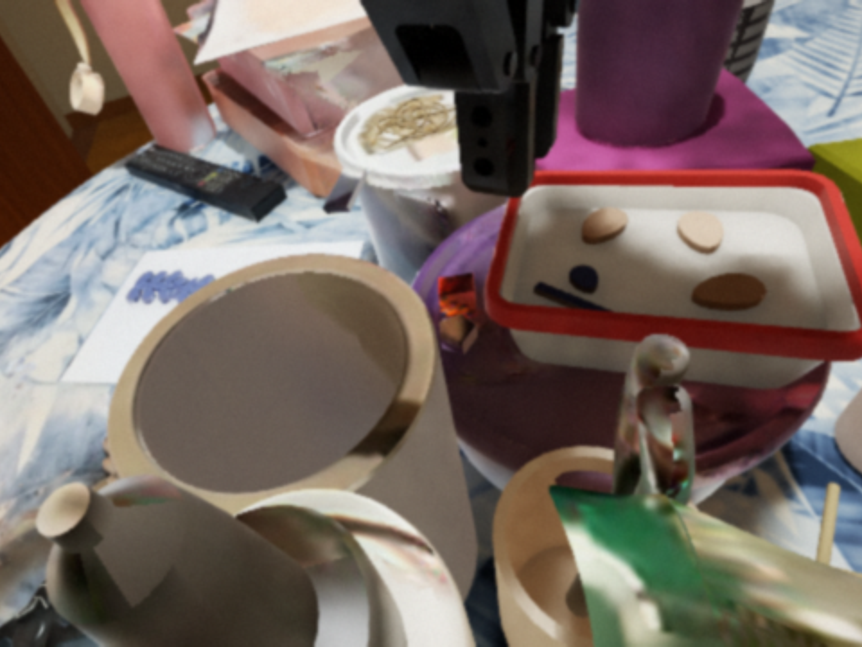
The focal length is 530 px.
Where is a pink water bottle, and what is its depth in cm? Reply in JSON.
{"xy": [157, 69], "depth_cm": 53.7}
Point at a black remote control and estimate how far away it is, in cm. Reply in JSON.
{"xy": [237, 202], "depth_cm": 48.6}
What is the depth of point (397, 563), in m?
0.088
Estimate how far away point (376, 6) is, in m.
0.105
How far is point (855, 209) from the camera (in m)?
0.301
